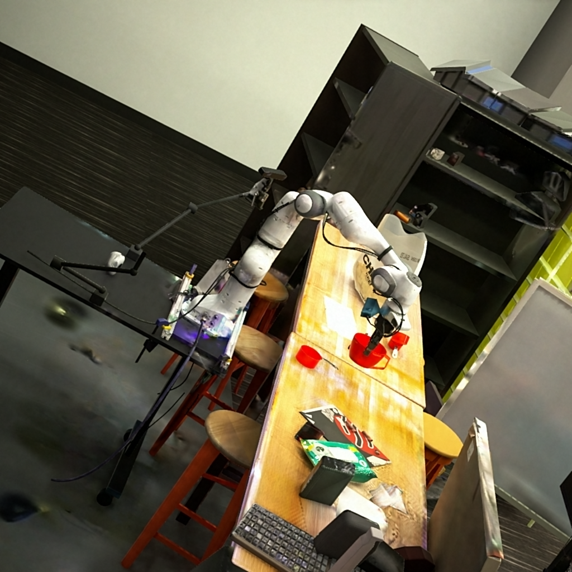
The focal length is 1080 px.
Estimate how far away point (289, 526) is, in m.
2.97
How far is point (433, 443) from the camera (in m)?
4.77
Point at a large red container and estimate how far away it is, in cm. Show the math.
Position in the image: (368, 362)
Opposite edges: (350, 344), (388, 363)
Apparent span = sqrt((388 - 350)^2 + (363 - 344)^2) = 42 px
True span: about 15.5 cm
Distance from the camera = focal length * true span / apparent span = 1080 * 15.5 / 42 = 398.6 cm
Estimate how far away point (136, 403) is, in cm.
504.8
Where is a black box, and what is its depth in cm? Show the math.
Position in the image: (323, 490)
Opposite edges: (312, 500), (342, 460)
Apparent span = sqrt((342 - 312)^2 + (500 - 460)^2) = 50 px
True span: about 14.8 cm
Distance from the camera = focal length * true span / apparent span = 1080 * 14.8 / 50 = 319.7 cm
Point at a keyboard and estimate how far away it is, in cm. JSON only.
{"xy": [274, 549], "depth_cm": 283.9}
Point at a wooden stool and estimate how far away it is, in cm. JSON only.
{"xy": [244, 435], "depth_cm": 394.4}
